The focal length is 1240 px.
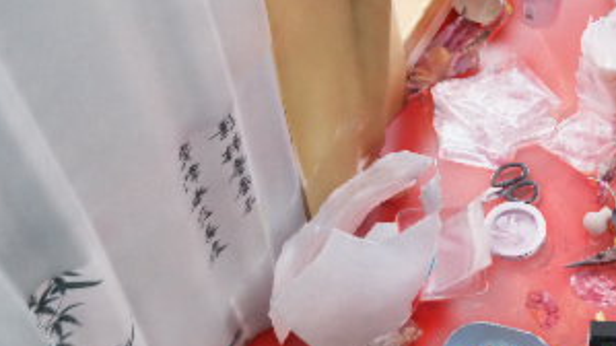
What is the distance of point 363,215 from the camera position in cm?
160.4

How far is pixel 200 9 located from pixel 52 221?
21.8 centimetres

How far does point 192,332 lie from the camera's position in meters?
1.376

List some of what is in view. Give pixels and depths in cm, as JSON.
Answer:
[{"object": "whitish cup", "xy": [470, 3], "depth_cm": 178.0}, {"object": "white bag", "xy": [384, 289], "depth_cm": 144.7}]

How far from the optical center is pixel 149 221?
1.166 meters

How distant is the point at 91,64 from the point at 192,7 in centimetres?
11.0

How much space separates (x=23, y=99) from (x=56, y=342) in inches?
10.84

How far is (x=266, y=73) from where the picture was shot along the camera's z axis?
124.0 centimetres

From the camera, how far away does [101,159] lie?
105.1 centimetres

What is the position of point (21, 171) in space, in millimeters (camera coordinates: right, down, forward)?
(-217, -1, 931)

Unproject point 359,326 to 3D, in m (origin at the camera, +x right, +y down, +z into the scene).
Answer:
(0.061, 0.183, 1.468)

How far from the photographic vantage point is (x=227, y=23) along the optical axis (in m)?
1.120

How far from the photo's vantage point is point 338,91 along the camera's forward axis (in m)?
1.440

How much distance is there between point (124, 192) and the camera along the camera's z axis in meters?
1.103

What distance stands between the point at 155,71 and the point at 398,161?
0.474m
